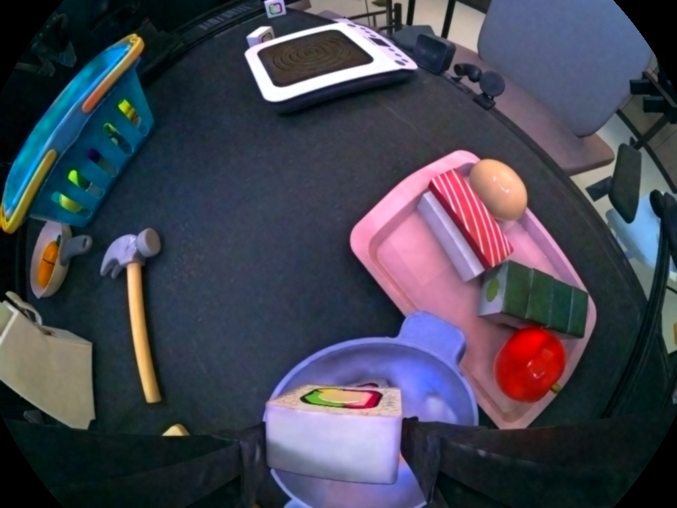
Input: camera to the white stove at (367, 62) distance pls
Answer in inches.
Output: 8.7 inches
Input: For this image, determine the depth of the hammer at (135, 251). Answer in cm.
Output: 18.5 centimetres
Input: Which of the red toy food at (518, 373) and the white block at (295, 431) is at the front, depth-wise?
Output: the white block
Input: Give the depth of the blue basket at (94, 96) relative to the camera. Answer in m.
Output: 0.134 metres
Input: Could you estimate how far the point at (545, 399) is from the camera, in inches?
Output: 5.4 inches
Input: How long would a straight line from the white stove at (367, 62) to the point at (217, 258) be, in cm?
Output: 24.8 centimetres
